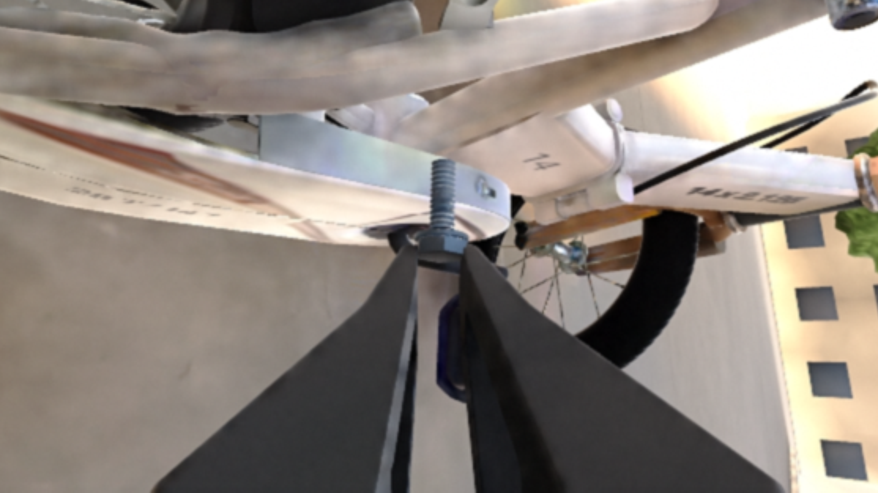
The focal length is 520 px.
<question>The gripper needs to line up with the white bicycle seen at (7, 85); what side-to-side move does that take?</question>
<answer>102 millimetres to the left.</answer>
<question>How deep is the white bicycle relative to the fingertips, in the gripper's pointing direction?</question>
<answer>28 millimetres.</answer>
